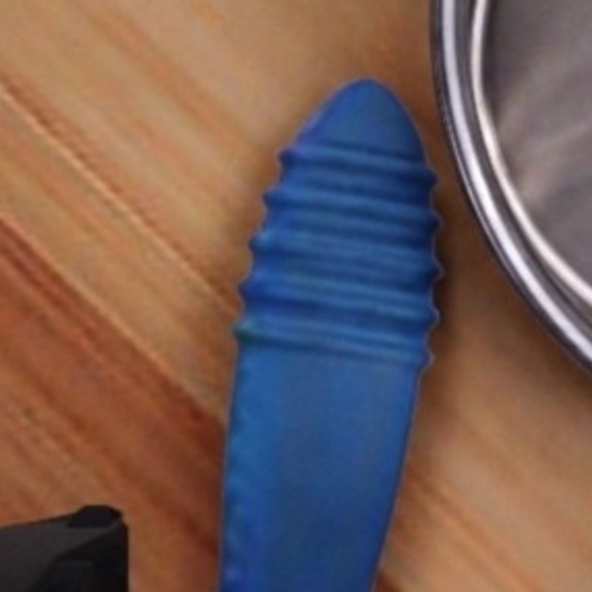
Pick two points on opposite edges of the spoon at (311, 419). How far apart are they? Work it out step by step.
Physical span: about 2.2 cm
Edge pixels: (230, 407), (409, 434)
Apparent span = sqrt((409 - 230)^2 + (434 - 407)^2) = 181 px
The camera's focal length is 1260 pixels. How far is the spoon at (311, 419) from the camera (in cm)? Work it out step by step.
Depth = focal length * physical span / apparent span = 1260 * 2.2 / 181 = 15.3 cm
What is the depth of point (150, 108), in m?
0.166
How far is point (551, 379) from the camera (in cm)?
16.9
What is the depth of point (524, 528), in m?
0.170
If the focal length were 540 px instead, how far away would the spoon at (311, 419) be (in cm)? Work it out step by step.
Depth = focal length * physical span / apparent span = 540 * 2.2 / 181 = 6.6 cm
